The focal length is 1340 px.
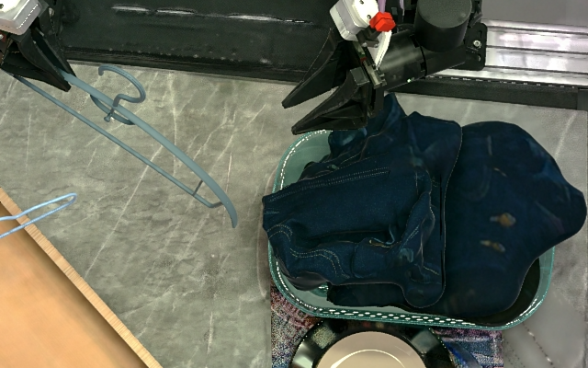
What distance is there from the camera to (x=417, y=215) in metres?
1.68

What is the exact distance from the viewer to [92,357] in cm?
181.7

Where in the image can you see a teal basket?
(306, 303)

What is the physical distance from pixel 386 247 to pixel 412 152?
132 millimetres

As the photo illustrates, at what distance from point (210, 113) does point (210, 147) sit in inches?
1.97

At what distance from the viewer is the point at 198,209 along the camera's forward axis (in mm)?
1868

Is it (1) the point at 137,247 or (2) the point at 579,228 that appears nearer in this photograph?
(2) the point at 579,228

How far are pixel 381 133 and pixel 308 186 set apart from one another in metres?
0.12

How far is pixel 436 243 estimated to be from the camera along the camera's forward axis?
1.72 metres

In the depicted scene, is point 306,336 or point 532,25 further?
point 532,25

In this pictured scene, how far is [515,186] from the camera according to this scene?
1730 millimetres

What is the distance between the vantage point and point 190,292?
184.1cm

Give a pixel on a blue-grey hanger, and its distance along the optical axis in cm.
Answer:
(209, 178), 156.1 cm

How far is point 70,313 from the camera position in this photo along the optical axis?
6.008 feet

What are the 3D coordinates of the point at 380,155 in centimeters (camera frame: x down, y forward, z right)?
(-3.7, 172.6, 11.2)

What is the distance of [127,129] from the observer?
74.66 inches

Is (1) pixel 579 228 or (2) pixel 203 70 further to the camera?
(2) pixel 203 70

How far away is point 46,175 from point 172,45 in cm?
25.7

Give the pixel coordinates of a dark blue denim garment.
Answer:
(397, 225)

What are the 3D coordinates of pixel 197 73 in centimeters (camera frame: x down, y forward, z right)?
(-15.8, 191.5, -13.7)
